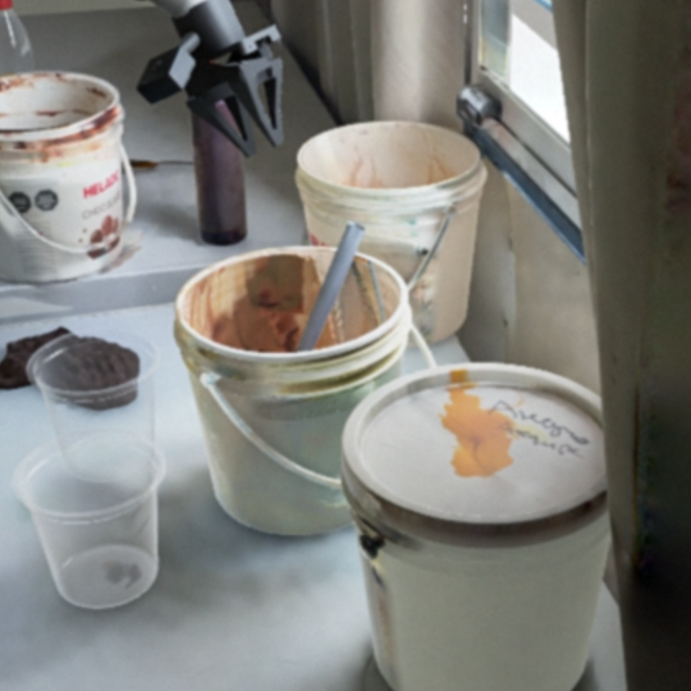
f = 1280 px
- What's the camera's distance to the clear plastic cup at column 114, row 471 (m)?
- Around 1.074 m.
- Checking: how far is the white lidded bucket at column 442, row 662 from my camera right now (m)?
- I'd say 0.877 m.
- which one closer to camera, the point at column 463, row 526 or the spatula spoon at column 312, row 332?
- It's the point at column 463, row 526.
- If you stretched a string from the white lidded bucket at column 442, row 662 straight to the point at column 123, row 235, how long would it be (m)?
- That's roughly 0.876 m.
- Check whether the distance from the camera to the point at column 347, row 511 exceeds 0.5 m. Return a boolean.
- True
- For this image, determine the depth of the point at column 537, row 411. I need it in m.
- 0.920 m from the camera.
